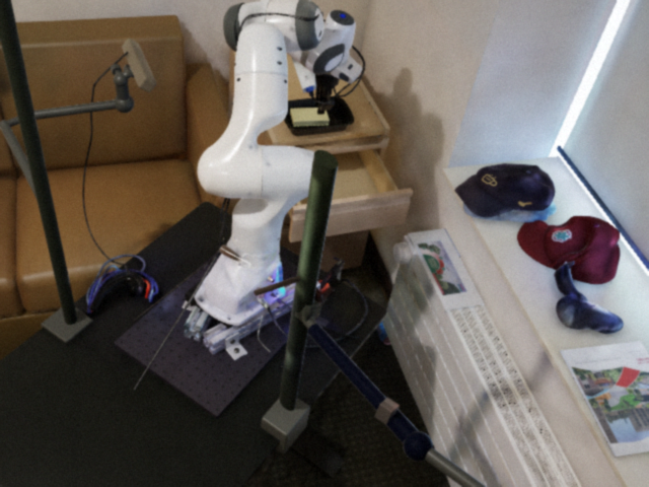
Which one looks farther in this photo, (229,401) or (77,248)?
(77,248)

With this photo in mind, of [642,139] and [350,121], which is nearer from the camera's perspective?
[642,139]

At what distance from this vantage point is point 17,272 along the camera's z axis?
7.114 feet

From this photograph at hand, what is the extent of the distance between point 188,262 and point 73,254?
529 mm

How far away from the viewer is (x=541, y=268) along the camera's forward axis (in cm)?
195.4

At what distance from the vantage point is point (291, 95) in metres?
2.427

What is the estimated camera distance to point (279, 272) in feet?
5.573

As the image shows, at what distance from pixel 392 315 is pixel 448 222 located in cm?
38.9

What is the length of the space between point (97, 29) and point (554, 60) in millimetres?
1394

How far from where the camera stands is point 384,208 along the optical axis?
2.282 m

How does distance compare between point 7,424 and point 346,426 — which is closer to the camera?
point 7,424

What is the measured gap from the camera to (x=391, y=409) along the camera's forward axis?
1143mm

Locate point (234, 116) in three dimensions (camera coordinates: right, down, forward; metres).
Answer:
(-0.181, -0.257, 1.486)

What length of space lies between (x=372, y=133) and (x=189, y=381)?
1.084 metres

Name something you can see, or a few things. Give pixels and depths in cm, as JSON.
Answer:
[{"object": "pale yellow sponge", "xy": [304, 119], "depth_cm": 230.8}, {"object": "dark blue cap", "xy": [479, 192], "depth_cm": 204.6}, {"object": "dark red cap", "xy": [587, 248], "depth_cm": 191.5}]

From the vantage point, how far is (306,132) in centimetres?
227.7

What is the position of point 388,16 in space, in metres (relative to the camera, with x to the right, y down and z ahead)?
(0.217, -0.764, 2.480)

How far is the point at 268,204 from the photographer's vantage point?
5.039 ft
